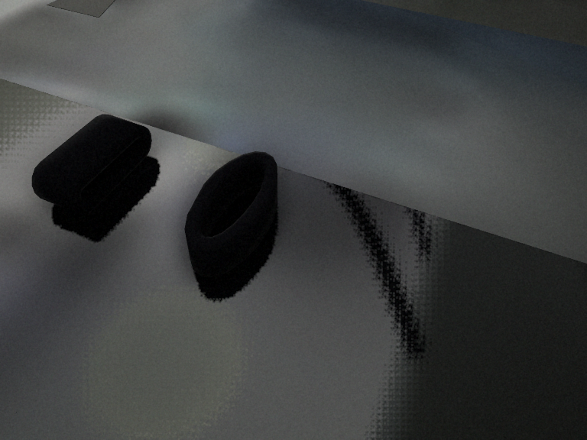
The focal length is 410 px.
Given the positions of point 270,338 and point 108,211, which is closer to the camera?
point 270,338

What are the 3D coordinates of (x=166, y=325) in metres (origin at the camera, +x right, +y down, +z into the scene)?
(-0.032, 0.026, 0.102)

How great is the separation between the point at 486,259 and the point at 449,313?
2.4 cm

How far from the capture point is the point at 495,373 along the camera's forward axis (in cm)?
9.7

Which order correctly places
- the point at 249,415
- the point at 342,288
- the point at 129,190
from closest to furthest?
1. the point at 249,415
2. the point at 342,288
3. the point at 129,190

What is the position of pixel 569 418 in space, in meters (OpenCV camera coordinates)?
(0.062, 0.045, 0.091)

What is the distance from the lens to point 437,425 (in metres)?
0.09

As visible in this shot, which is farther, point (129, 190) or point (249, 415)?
point (129, 190)

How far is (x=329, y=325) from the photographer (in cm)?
10.4

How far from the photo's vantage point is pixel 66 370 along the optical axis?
9.4 centimetres

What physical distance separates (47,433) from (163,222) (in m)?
0.06

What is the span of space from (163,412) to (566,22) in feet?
0.71

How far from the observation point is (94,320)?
0.10 m

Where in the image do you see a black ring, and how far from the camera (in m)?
(113, 158), 0.126 m

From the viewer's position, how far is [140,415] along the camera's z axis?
0.289 ft

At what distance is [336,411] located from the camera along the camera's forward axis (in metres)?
0.09

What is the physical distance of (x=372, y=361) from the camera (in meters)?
0.10

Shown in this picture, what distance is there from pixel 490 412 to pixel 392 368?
23 mm
